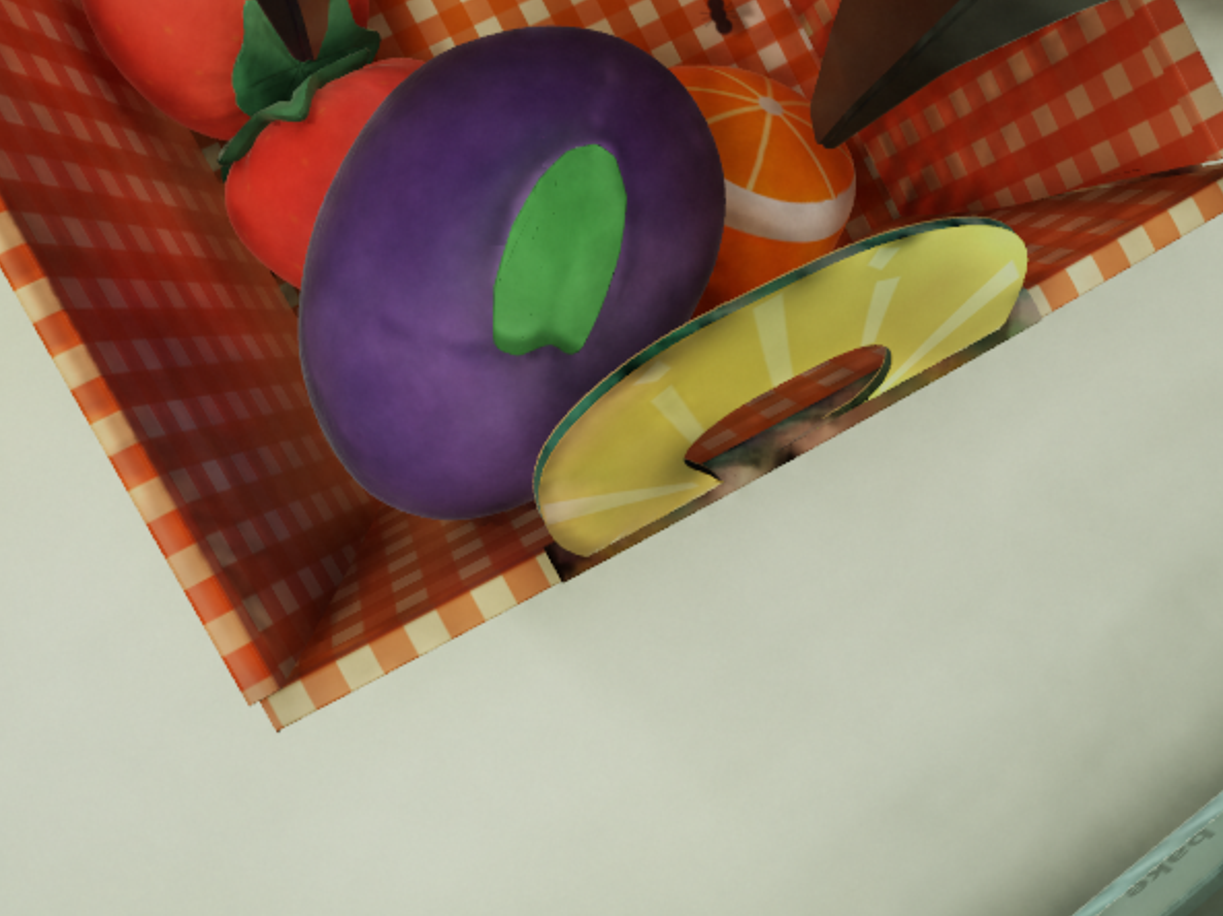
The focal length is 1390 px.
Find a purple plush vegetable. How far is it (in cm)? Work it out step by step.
Position in the image: (444, 230)
Edges: (330, 446), (663, 64)
Size in pixels = √((663 − 330)² + (446 − 64)²) = 507 px
Physical size ≈ 7.8 cm
Depth = focal length × physical size / size in pixels = 1390 × 7.8 / 507 = 21.4 cm
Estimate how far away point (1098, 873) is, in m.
0.322
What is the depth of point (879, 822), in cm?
31.3
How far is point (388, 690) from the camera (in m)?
0.295
